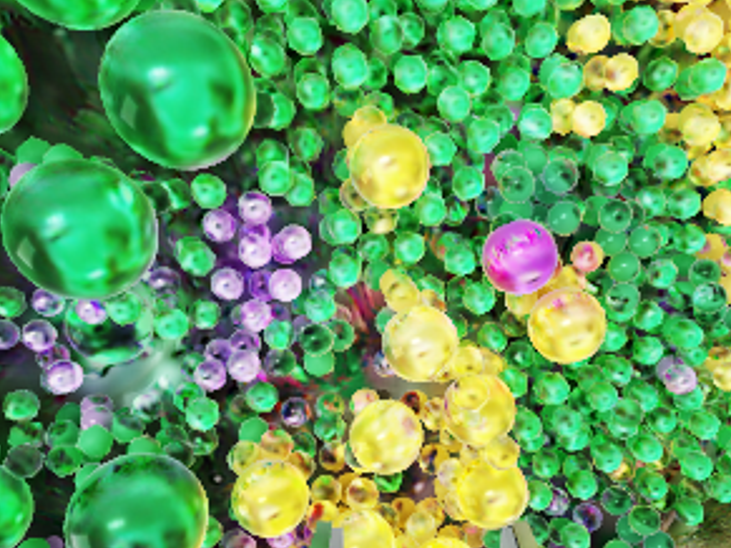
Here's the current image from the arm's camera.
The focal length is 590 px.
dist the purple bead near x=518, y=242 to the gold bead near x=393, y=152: 0.058 m
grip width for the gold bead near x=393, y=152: 0.028 m
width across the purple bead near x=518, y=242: 0.028 m
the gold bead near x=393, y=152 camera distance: 0.201 m
